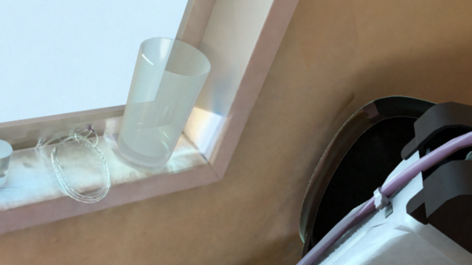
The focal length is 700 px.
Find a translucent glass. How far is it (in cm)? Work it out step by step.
Pixel: (167, 113)
Edge pixels: (148, 166), (179, 40)
Apparent size = √((179 − 148)² + (166 − 40)²) = 130 px
Physical size ≈ 12.7 cm
Depth = focal length × physical size ÷ apparent size = 700 × 12.7 ÷ 130 = 68.4 cm
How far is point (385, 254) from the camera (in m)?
0.362
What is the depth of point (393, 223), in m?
0.356
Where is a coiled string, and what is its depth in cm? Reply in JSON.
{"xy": [91, 146], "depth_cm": 67.5}
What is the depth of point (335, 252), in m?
0.393
